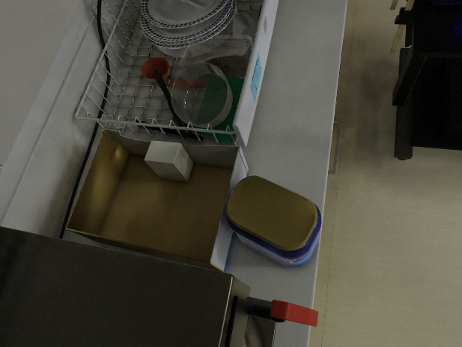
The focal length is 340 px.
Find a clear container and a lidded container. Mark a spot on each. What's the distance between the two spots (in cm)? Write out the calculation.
Clear container: pixel (202, 90), depth ≈ 84.0 cm
Lidded container: pixel (262, 201), depth ≈ 58.7 cm
Offset in the image plane ≈ 28.5 cm
Depth offset = 84.0 - 58.7 = 25.3 cm
Distance = sqrt(offset in the image plane^2 + depth offset^2) = sqrt(28.5^2 + 25.3^2) = 38.1 cm
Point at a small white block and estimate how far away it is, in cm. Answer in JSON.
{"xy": [166, 162], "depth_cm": 71.9}
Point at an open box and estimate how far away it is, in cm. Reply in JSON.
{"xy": [165, 208], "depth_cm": 79.1}
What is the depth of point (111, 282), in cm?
29.3
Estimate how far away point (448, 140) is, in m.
1.440
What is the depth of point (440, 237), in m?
1.401
